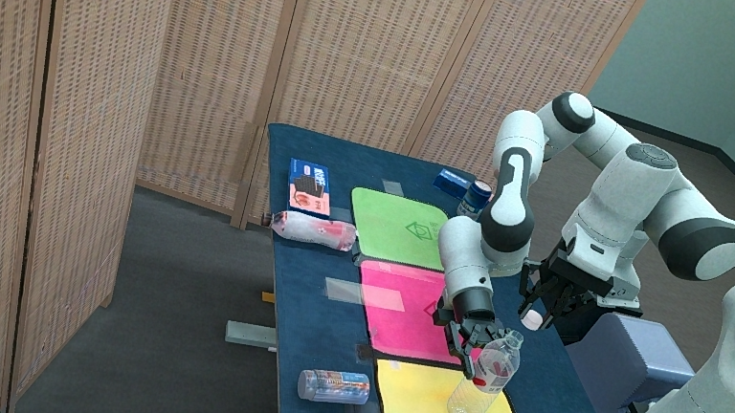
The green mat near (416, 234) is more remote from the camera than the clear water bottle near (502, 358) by 0.6 m.
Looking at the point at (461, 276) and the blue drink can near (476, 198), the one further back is the blue drink can near (476, 198).
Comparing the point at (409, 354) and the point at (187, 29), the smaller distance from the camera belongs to the point at (409, 354).
